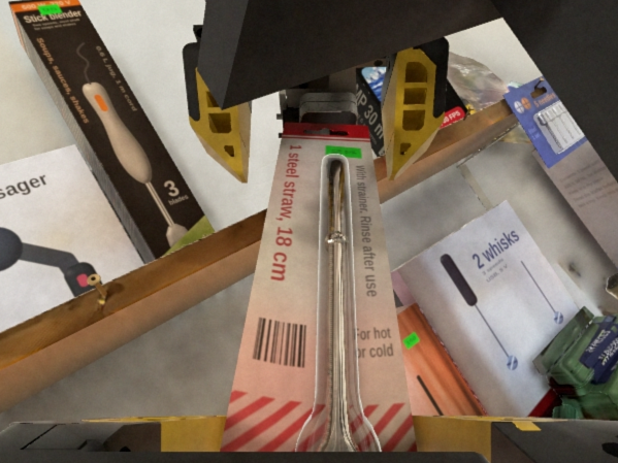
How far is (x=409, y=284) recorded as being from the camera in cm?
53.6

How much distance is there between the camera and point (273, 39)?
86 mm

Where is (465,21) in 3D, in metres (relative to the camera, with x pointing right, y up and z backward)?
(0.052, 0.070, -0.136)

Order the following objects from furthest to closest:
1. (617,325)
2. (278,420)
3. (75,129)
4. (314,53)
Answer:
(617,325) → (75,129) → (278,420) → (314,53)

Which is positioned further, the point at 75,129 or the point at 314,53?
the point at 75,129

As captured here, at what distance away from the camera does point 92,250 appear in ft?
1.382

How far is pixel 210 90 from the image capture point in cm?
10.0

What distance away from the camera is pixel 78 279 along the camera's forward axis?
0.407 metres

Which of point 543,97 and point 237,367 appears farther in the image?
point 543,97

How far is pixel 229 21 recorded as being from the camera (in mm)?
80

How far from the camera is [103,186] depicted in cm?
47.5

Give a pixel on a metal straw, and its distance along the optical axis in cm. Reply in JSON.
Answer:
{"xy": [314, 255], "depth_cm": 17.4}

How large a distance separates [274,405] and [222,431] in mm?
18

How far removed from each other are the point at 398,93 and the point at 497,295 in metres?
0.473

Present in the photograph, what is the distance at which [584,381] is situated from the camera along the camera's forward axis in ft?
1.666

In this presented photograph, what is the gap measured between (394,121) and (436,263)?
395 millimetres

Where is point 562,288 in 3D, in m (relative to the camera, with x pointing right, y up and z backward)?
(0.407, -0.091, -0.646)

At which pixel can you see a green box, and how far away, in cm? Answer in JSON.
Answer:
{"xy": [605, 329], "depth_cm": 57.5}

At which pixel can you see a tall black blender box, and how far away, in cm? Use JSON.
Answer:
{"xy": [50, 45], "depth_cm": 45.7}

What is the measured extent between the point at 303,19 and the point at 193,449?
9.5cm
